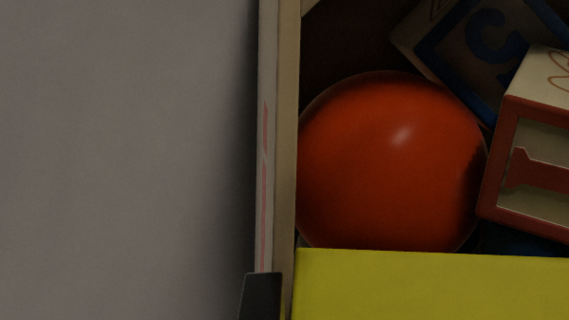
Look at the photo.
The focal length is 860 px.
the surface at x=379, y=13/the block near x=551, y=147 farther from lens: the surface at x=379, y=13
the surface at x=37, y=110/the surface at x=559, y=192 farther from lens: the surface at x=37, y=110
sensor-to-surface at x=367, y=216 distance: 18.4 cm
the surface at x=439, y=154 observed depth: 18.4 cm
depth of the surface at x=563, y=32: 19.7 cm
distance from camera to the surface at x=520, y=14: 19.6 cm
